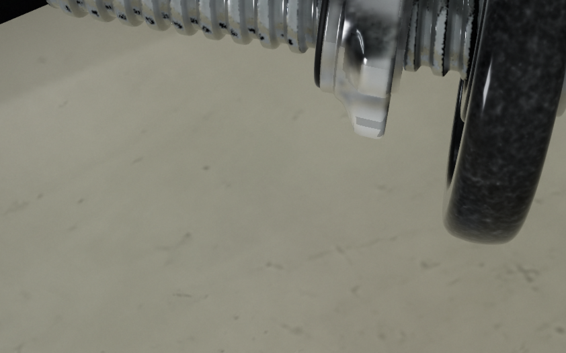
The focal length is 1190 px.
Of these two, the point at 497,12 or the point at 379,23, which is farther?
the point at 379,23

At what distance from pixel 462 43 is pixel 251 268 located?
0.238 m

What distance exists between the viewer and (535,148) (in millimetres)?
223

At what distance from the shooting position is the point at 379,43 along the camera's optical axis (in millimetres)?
241

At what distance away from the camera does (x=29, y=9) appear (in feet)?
3.017

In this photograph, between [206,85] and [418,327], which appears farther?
[206,85]

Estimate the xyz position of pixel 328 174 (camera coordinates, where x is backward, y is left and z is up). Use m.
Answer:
(-0.495, -0.019, 0.001)

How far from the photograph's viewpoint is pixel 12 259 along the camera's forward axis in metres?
0.479

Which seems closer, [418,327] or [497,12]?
[497,12]

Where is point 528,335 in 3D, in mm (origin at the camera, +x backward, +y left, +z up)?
(-459, -95, -62)

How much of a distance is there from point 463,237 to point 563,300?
0.747 feet

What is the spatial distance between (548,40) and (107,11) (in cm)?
10.1

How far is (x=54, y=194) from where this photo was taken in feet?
1.615

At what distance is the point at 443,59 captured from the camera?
25.4cm

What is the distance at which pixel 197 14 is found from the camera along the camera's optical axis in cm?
26.0

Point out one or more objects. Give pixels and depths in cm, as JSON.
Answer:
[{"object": "silver star nut", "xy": [353, 41], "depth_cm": 24.4}, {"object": "black weight plate", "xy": [495, 96], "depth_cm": 21.9}]

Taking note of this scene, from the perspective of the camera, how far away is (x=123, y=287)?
0.472m
